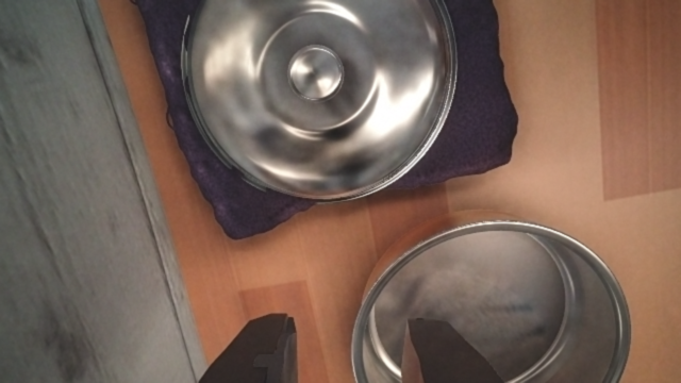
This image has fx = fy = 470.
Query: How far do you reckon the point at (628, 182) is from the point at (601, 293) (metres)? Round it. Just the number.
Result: 0.04
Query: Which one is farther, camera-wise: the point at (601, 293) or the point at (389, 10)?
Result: point at (601, 293)
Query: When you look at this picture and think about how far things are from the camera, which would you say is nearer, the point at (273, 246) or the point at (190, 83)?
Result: point at (190, 83)
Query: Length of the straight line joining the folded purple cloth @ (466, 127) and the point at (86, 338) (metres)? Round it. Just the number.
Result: 0.13
